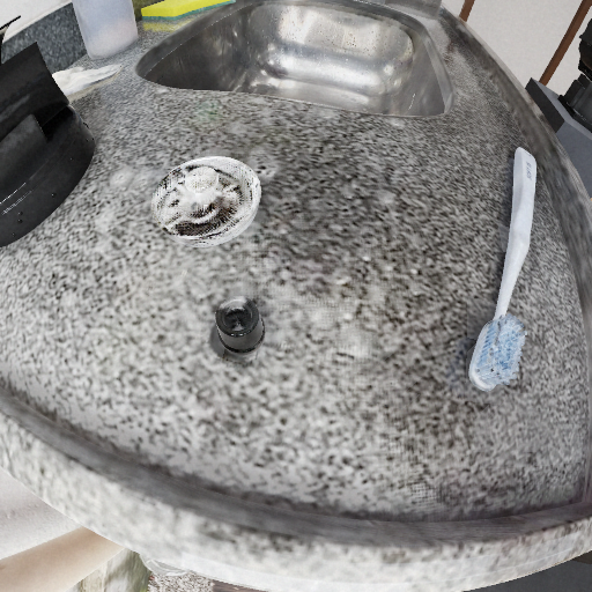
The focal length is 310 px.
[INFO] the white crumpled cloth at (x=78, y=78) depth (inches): 6
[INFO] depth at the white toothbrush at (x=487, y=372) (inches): 3
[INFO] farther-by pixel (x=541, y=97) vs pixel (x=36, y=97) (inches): 8
